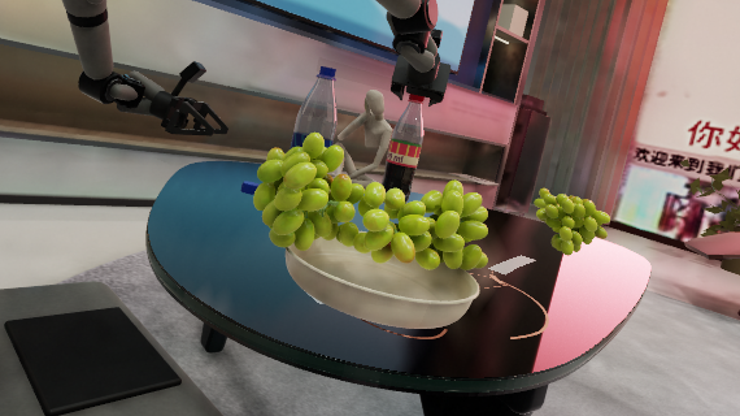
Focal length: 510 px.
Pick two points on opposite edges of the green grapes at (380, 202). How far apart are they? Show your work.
Physical size ≈ 24.4 cm
Edge pixels: (261, 183), (485, 220)
Size in pixels = √((485 − 261)² + (220 − 183)²) = 227 px
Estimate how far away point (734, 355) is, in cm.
175.3
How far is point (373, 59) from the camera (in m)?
2.657
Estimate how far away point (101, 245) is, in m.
1.516
